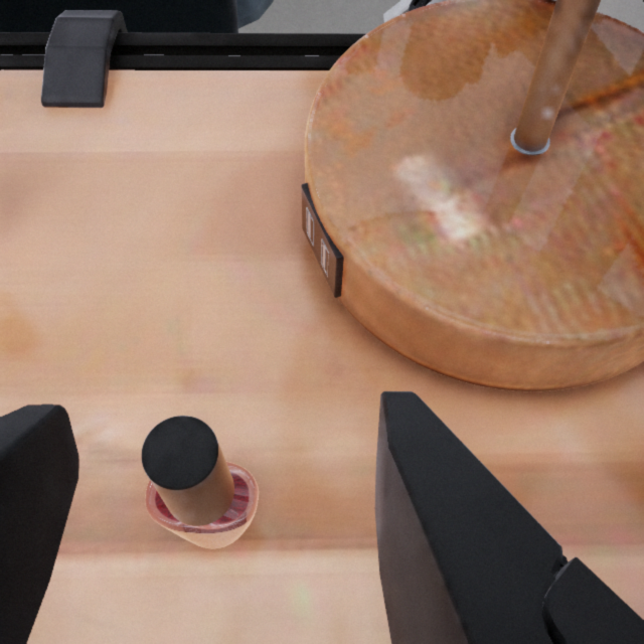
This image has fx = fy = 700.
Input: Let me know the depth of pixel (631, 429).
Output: roughly 0.21 m
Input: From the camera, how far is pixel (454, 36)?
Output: roughly 0.23 m
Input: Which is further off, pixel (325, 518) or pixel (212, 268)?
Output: pixel (212, 268)
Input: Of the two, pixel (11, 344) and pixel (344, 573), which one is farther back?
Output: pixel (11, 344)
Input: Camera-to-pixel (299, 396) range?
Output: roughly 0.21 m
